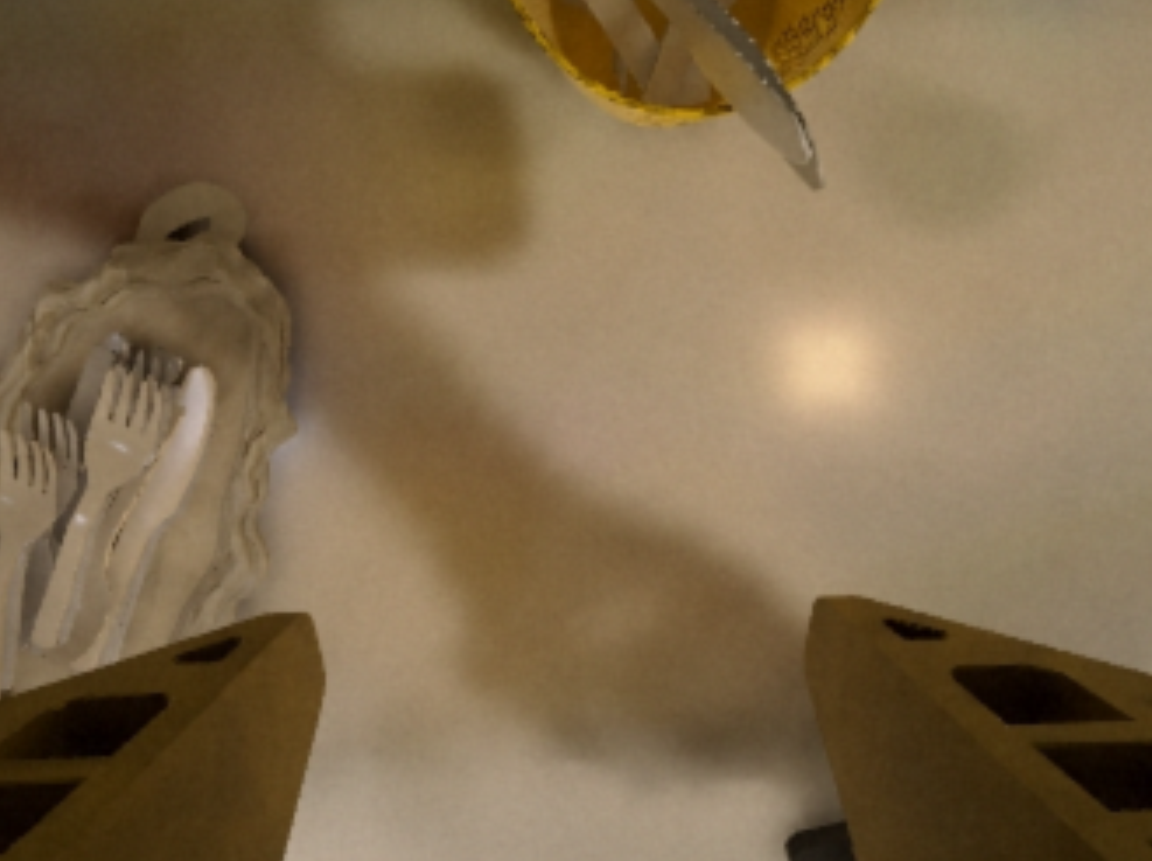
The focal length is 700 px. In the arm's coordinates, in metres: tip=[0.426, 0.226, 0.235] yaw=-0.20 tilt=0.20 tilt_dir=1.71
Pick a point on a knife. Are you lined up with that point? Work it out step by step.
Knife: at (176, 467)
Where the gripper would land: (593, 332)
Offset right in the picture ≈ -0.175 m
Offset up in the picture ≈ -0.054 m
Picture right, in the arm's axes = (cos(yaw), sin(yaw)) = (cos(-0.20), sin(-0.20)) = (0.980, -0.199)
Picture up, in the arm's axes = (-sin(yaw), cos(yaw)) = (0.199, 0.980)
Move = offset right × picture right + offset up × picture up = -0.175 × (0.980, -0.199) + (-0.054) × (0.199, 0.980) = (-0.182, -0.018) m
Goal = tip + move = (0.426, 0.226) + (-0.182, -0.018) = (0.244, 0.208) m
Distance to move = √((-0.182)² + (-0.018)²) = 0.183 m
Lined up (within 0.02 m)? 0.183 ≥ 0.02, so no
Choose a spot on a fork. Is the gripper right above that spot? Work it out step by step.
Fork: at (19, 519)
Where the gripper would land: (593, 332)
Offset right in the picture ≈ -0.225 m
Offset up in the picture ≈ -0.066 m
Picture right, in the arm's axes = (cos(yaw), sin(yaw)) = (cos(-0.20), sin(-0.20)) = (0.980, -0.199)
Picture up, in the arm's axes = (-sin(yaw), cos(yaw)) = (0.199, 0.980)
Move = offset right × picture right + offset up × picture up = -0.225 × (0.980, -0.199) + (-0.066) × (0.199, 0.980) = (-0.234, -0.020) m
Goal = tip + move = (0.426, 0.226) + (-0.234, -0.020) = (0.192, 0.206) m
Distance to move = √((-0.234)² + (-0.020)²) = 0.235 m
Lined up (within 0.02 m)? 0.235 ≥ 0.02, so no
